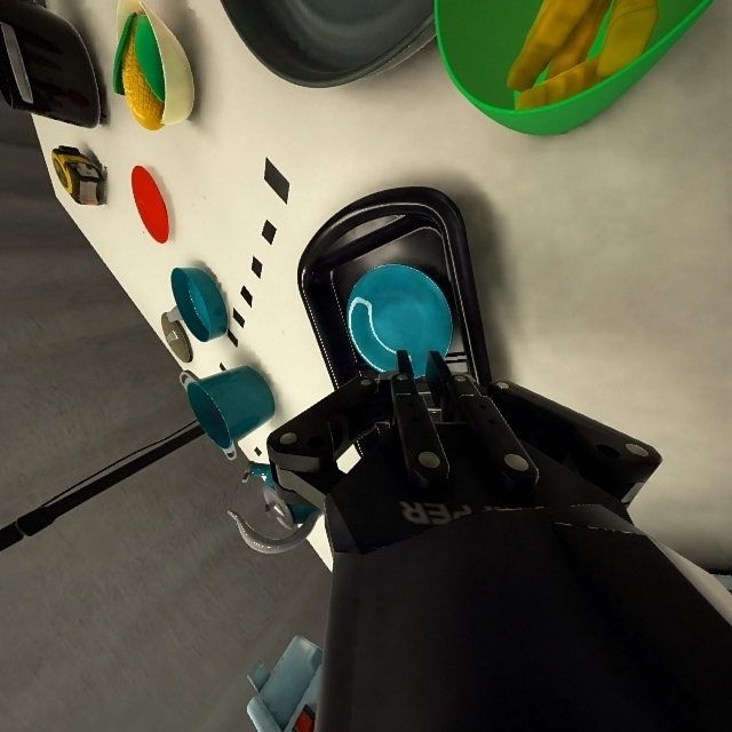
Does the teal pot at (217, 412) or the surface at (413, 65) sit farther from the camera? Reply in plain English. Between the surface at (413, 65) and the teal pot at (217, 412), the one that lies farther from the camera is the teal pot at (217, 412).
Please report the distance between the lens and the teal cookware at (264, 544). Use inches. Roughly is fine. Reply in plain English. In camera coordinates, the teal cookware at (264, 544) has a depth of 12 in.
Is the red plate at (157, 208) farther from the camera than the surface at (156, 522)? No.
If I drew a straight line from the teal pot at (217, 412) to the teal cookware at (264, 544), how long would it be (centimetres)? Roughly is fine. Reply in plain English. A string stretched from the teal pot at (217, 412) to the teal cookware at (264, 544) would measure 23 cm.
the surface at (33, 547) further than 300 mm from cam Yes.
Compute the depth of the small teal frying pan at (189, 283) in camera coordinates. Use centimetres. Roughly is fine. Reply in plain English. The small teal frying pan at (189, 283) is at a depth of 41 cm.
